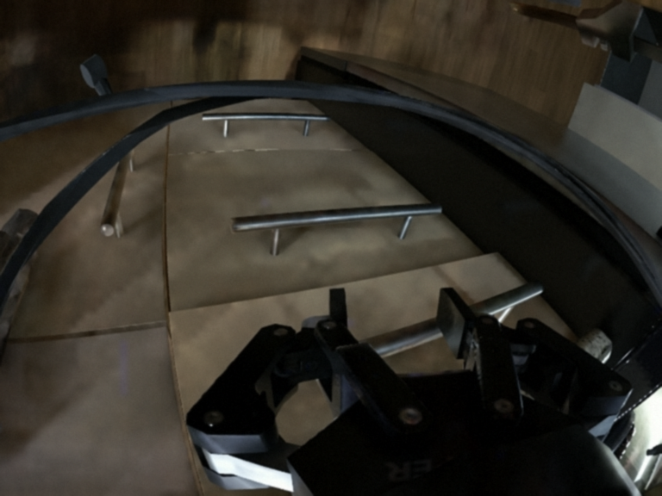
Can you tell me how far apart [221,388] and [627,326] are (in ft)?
1.00

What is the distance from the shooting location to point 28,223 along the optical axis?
0.19 metres

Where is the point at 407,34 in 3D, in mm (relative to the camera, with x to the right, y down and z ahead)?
(225, -631, 798)

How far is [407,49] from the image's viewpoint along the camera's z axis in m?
0.83

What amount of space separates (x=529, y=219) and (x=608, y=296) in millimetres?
110

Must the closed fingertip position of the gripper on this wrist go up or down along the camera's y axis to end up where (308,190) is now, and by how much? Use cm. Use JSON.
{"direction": "up", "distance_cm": 9.4}

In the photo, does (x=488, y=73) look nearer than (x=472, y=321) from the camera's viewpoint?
No

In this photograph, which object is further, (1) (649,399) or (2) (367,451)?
(1) (649,399)

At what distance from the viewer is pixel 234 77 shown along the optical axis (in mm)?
709

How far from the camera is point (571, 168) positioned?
0.820 ft

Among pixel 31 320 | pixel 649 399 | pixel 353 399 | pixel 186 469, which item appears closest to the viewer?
pixel 353 399

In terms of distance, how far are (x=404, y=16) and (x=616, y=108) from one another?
1.31 meters

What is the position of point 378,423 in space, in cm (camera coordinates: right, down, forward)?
(1.2, 4.3, 7.2)

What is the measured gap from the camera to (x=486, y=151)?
322 mm

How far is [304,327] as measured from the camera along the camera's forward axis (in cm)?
13.0

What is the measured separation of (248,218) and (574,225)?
28.6 cm

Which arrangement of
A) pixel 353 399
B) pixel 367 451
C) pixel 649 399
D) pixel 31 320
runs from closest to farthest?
1. pixel 367 451
2. pixel 353 399
3. pixel 31 320
4. pixel 649 399

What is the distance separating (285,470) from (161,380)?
0.13 metres

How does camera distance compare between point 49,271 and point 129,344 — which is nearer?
point 129,344

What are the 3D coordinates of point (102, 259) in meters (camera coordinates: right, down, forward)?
(-0.187, 0.010, 0.221)

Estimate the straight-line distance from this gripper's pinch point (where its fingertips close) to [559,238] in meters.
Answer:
0.20

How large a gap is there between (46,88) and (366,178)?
77.8 centimetres

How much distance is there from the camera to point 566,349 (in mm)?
94

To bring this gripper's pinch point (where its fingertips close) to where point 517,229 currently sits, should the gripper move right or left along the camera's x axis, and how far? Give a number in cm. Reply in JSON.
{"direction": "right", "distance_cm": 15.9}

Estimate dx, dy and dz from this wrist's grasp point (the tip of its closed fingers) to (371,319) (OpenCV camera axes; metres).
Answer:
(-0.005, 0.019, 0.044)

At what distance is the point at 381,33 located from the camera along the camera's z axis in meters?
0.77

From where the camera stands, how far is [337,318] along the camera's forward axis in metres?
0.13
